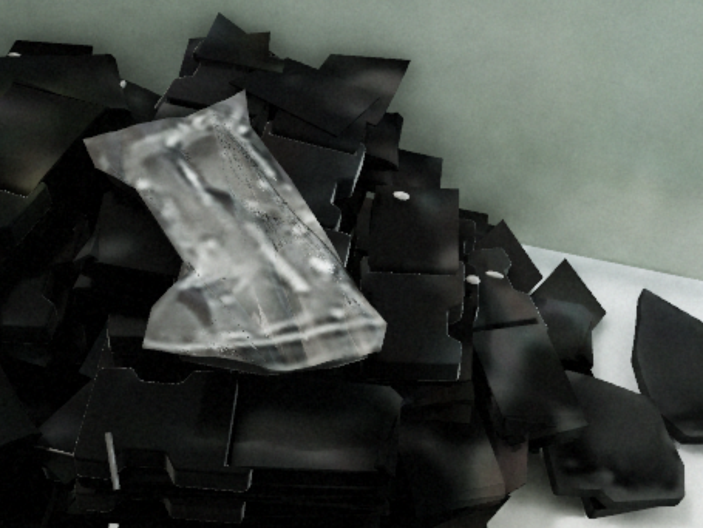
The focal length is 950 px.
The camera's distance to point 268,3 is greater than its distance to point 234,490 by 12 cm.
Along the camera's viewing axis, point 671,388 is 50 cm out.
Ranking point 438,244 and point 189,292 by depth, the farther comes out as point 438,244.
The distance from the camera to point 124,315 is 39 cm.
The estimated depth of point 595,249 from the camera is 56 cm.
Measured point to point, point 595,249 and point 124,315 are 29 cm apart.
